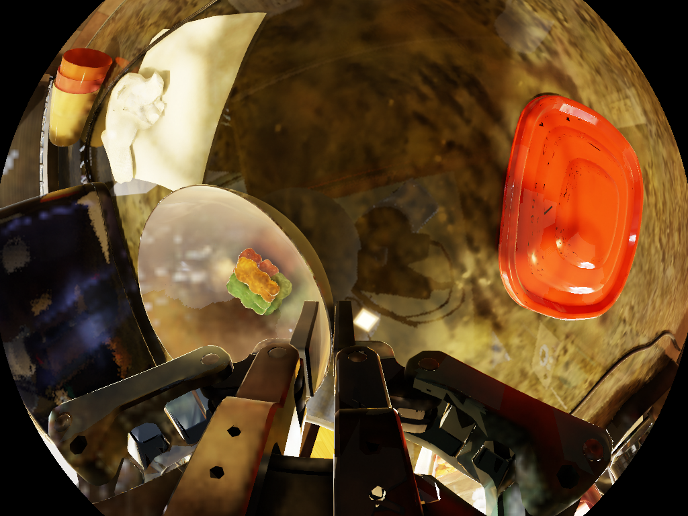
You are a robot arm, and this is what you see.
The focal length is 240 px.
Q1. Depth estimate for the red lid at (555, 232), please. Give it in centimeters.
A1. roughly 11.4 centimetres

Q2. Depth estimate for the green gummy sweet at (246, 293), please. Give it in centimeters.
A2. roughly 13.9 centimetres

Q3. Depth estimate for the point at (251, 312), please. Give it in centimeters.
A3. roughly 16.0 centimetres

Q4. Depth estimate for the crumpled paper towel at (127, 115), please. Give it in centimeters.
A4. roughly 12.6 centimetres

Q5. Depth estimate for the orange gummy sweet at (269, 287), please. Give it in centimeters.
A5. roughly 13.4 centimetres

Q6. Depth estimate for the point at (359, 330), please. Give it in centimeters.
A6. roughly 15.9 centimetres

